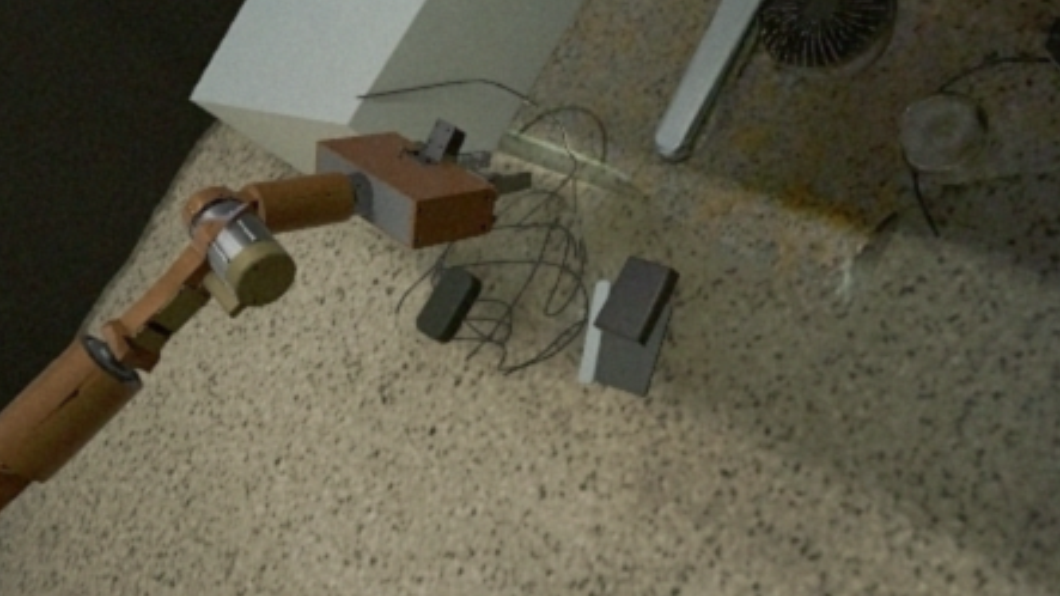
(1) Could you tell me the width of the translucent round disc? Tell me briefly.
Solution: I'd put it at 0.4 feet.
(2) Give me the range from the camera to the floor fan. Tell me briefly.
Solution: I'd estimate 5.2 feet.
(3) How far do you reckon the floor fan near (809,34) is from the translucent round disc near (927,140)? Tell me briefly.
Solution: Estimated: 0.8 feet.
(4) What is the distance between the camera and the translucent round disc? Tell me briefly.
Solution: The camera is 4.7 feet from the translucent round disc.
